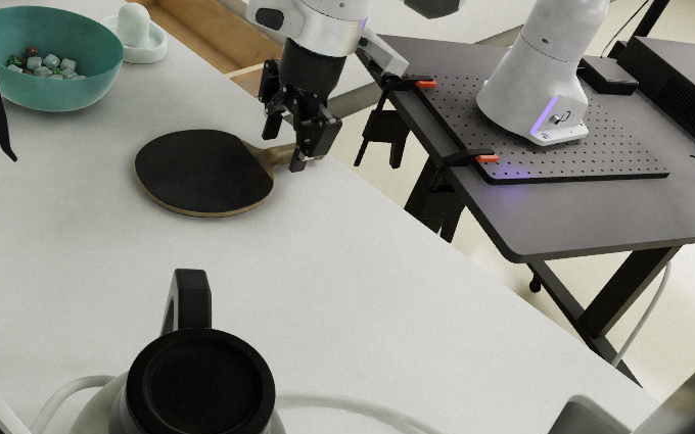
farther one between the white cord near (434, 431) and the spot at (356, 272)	the spot at (356, 272)
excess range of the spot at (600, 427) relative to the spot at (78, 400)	7.6 in
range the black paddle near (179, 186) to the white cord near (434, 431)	15.5 in
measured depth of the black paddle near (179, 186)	30.9 in
